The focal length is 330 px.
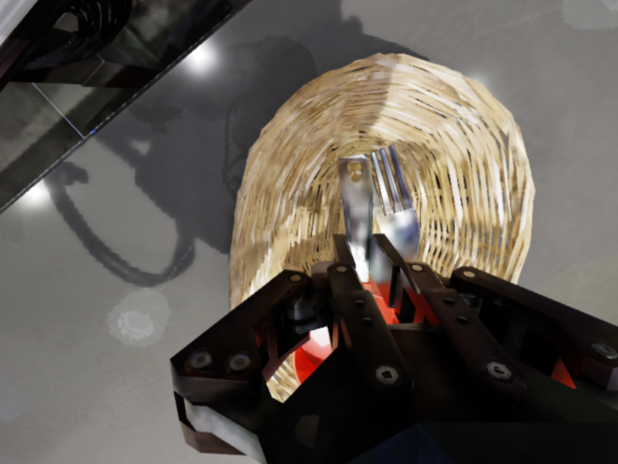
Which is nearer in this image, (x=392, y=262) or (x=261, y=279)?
(x=392, y=262)

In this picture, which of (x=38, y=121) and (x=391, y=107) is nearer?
(x=391, y=107)

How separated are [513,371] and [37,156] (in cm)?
141.1

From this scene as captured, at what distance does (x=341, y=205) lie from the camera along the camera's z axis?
21.6 cm

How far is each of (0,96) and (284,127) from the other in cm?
133.0

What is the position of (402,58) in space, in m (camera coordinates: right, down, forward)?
(0.039, -0.074, 0.138)

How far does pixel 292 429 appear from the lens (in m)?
0.071

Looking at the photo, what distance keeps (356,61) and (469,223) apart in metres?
0.118

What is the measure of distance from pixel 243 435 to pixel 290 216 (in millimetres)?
150

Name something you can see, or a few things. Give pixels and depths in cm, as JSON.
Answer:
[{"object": "wicker basket", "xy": [262, 219], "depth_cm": 18.4}, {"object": "metal fork", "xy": [403, 225], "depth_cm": 21.6}]

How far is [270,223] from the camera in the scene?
0.196 m

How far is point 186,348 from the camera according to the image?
0.283ft

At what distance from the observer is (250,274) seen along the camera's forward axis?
19.0 cm

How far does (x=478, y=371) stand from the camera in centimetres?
7.4

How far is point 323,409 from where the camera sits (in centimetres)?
7.5

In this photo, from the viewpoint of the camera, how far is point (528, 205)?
165 mm

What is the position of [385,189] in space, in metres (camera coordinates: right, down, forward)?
(0.050, -0.028, 0.212)

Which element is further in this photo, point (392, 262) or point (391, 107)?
point (391, 107)
